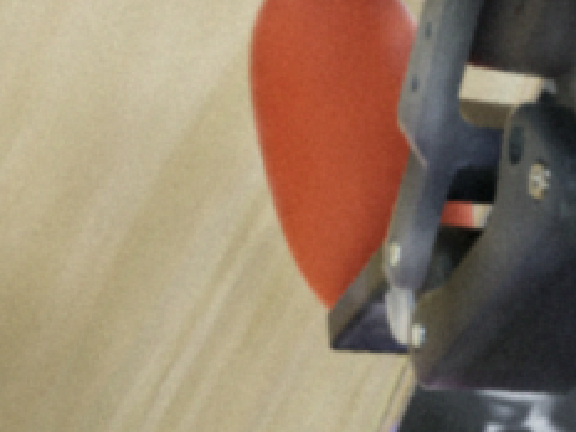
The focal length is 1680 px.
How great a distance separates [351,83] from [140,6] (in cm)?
11.4

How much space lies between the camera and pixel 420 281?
11.05 inches

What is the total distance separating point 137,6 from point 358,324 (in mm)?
153

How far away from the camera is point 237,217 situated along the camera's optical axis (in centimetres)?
41.1

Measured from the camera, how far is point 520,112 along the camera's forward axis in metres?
0.239

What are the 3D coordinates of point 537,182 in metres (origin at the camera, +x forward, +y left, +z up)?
(0.232, -0.035, 0.005)

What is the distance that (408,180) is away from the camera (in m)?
0.280

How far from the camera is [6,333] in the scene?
39.9 cm

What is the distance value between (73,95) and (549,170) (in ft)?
0.710

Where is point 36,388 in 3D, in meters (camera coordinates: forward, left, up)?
(0.394, 0.058, -0.040)

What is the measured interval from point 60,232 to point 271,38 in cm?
8.8

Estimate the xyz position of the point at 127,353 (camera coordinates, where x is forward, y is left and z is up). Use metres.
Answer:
(0.397, 0.038, -0.032)

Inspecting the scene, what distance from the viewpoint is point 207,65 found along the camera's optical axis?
0.428 m

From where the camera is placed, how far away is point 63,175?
0.416 metres

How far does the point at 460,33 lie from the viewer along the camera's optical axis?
26.2 centimetres

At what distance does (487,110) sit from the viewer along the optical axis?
27.7 cm
